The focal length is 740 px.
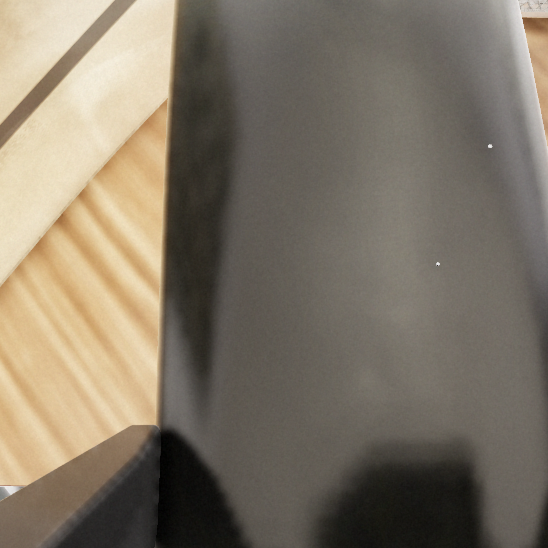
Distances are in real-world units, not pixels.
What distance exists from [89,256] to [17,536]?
0.165 metres

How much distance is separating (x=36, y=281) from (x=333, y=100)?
0.461 ft

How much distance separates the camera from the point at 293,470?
0.097 m

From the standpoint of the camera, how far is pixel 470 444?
0.310 ft

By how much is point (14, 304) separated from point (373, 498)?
16.0 centimetres

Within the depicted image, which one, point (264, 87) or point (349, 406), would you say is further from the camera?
point (264, 87)

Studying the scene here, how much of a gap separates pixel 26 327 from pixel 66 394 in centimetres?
2.5

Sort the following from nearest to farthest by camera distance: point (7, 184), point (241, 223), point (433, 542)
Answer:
point (433, 542) → point (241, 223) → point (7, 184)

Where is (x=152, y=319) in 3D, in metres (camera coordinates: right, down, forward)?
(-0.036, 0.013, 0.217)

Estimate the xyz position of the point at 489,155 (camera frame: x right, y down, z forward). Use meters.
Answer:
(0.031, -0.017, 0.109)

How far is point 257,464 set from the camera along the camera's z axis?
9.8 cm

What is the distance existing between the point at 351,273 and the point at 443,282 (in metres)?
0.013

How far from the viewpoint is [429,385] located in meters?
0.098

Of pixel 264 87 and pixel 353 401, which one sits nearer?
pixel 353 401

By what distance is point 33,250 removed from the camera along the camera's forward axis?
0.230 m

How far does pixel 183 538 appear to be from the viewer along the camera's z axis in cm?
9.8

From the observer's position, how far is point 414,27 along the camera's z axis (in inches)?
4.65

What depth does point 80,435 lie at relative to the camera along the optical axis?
0.678 feet

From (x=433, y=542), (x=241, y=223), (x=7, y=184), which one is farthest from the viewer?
(x=7, y=184)

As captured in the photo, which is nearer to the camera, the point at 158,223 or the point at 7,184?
the point at 7,184

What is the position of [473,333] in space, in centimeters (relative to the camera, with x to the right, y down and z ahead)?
(2.7, 0.8, 9.9)

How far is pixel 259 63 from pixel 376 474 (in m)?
0.067

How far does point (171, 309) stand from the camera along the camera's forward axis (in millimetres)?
111
